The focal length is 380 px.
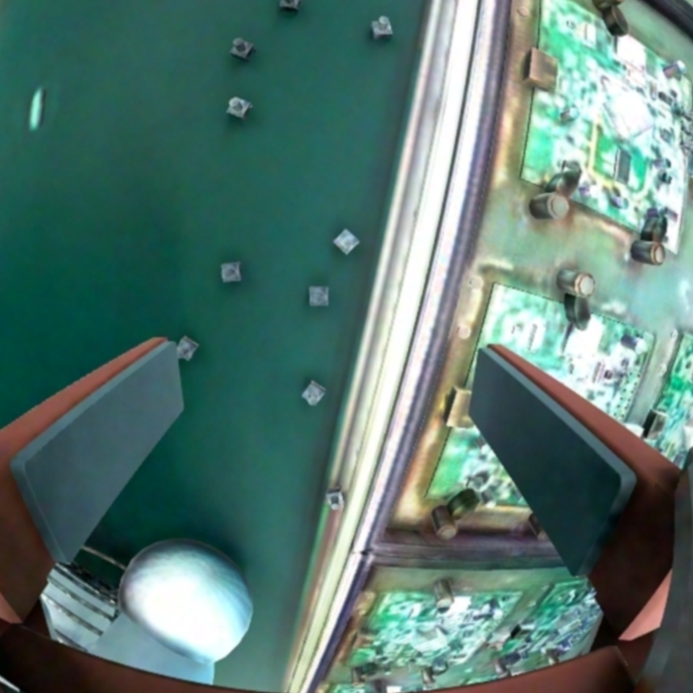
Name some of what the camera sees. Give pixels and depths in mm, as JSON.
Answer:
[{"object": "silver conveyor rails", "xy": [469, 3], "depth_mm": 96}, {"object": "green circuit board", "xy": [584, 127], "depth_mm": 117}]

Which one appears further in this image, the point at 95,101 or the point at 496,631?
the point at 496,631

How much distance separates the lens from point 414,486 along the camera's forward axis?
0.161 meters

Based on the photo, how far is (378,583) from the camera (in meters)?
0.180

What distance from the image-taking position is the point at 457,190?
0.381ft

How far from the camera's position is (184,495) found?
15.4 centimetres

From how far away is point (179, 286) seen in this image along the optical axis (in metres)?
0.128

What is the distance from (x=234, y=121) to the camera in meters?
0.112

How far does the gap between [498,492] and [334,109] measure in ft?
0.580

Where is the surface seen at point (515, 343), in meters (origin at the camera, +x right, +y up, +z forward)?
(0.068, 0.002, 0.143)

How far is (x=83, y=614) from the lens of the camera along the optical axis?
10.4cm

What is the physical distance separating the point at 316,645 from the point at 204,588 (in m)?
0.122

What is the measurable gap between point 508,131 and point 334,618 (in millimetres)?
249

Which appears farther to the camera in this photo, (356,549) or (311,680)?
(311,680)

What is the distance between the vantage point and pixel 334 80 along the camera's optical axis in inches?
4.31

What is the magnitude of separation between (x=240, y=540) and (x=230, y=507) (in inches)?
0.85

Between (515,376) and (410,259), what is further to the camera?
(410,259)

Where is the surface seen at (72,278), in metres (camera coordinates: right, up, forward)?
(-0.110, 0.029, 0.125)
